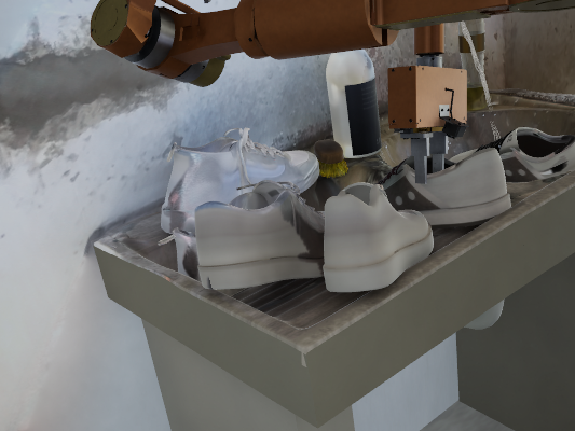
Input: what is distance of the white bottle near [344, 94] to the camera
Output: 47.0 inches
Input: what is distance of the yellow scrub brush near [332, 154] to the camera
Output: 45.5 inches
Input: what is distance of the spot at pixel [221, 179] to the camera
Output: 39.3 inches
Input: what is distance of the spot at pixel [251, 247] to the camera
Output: 30.1 inches
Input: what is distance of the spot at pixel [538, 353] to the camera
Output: 60.9 inches
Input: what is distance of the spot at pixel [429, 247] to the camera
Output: 32.7 inches
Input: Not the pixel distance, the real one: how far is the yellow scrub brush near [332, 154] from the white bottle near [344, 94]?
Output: 4.9 inches
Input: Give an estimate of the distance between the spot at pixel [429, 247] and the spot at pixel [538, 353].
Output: 34.9 inches
